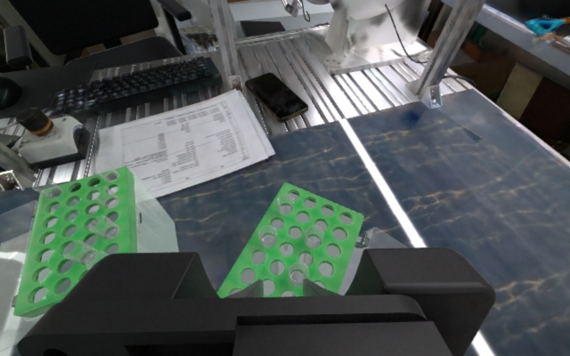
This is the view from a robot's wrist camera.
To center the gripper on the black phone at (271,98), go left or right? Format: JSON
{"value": "left"}
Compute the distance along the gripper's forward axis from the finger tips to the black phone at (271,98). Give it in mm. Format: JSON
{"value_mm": 441}
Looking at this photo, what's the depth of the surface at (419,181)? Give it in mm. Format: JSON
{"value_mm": 405}
